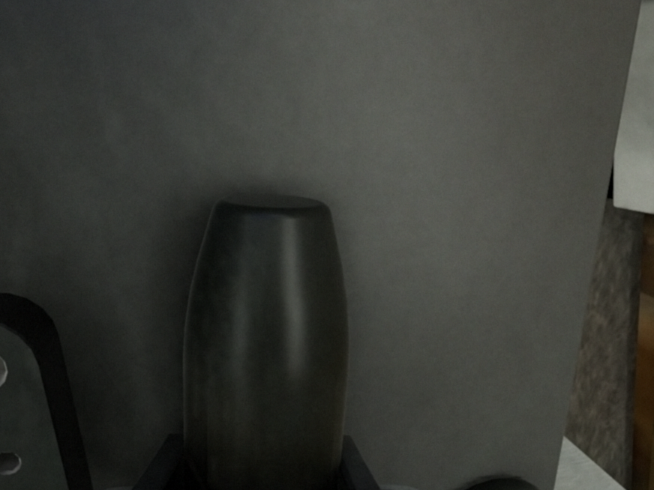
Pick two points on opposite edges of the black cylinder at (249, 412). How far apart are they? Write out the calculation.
True span ≈ 3.6 cm
Opposite edges: (183, 410), (344, 415)
Span in pixels = √((344 - 183)² + (415 - 410)²) = 161 px
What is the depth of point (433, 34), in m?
0.11
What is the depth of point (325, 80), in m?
0.11
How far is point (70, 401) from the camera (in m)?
0.12
